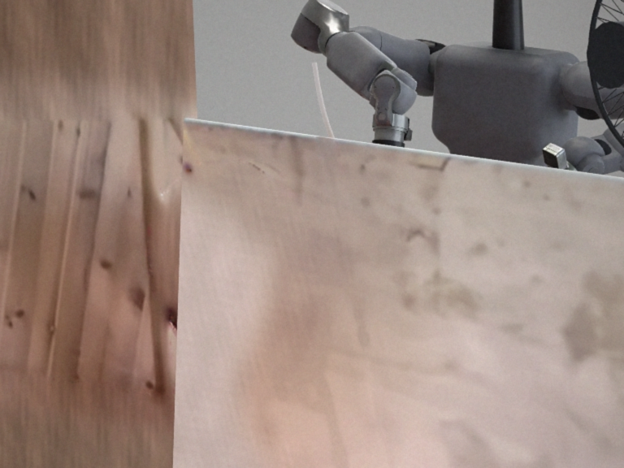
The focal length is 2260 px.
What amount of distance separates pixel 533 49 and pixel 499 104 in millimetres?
162

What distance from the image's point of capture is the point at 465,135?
5058mm

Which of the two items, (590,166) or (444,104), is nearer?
(590,166)

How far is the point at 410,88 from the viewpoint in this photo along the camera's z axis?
4.655 m

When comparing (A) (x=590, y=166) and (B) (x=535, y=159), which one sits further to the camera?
(B) (x=535, y=159)

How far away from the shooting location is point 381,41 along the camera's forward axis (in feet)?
16.544

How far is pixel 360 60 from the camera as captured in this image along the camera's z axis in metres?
4.743

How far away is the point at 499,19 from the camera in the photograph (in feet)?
16.482

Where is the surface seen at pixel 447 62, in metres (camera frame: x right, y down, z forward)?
(0.303, -0.383, 5.060)

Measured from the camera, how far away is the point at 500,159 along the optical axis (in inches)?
198.17

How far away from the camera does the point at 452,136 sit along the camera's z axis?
5079 mm

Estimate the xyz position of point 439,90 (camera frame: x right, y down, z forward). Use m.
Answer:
(0.288, -0.323, 5.081)

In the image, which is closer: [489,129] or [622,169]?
[622,169]

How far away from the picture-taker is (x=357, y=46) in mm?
4773

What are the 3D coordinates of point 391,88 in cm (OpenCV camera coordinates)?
(16.2, -29.8, 462.0)

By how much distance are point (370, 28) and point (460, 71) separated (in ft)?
0.727

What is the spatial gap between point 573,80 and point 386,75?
0.503 metres

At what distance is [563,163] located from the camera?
4596 millimetres

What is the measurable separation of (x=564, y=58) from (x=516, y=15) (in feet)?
0.470

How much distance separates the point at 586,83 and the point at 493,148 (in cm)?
26.8

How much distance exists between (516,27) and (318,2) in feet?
1.499
